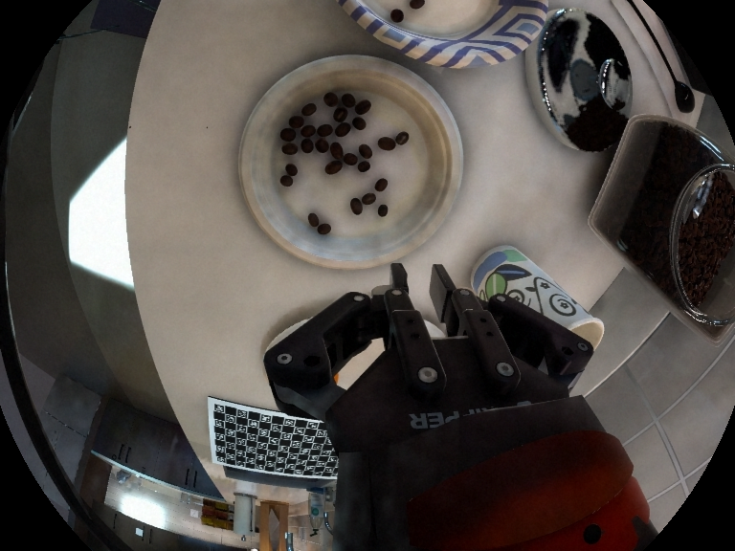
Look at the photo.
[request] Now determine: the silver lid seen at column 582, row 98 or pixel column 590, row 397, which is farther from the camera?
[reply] Pixel column 590, row 397 is farther.
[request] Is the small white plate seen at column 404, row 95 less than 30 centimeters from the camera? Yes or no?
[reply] yes
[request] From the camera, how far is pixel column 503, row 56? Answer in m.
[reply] I'd estimate 0.104 meters.
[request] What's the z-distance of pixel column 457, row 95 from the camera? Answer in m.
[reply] About 0.149 meters.
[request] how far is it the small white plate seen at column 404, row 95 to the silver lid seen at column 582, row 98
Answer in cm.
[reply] I get 14.4 centimeters.
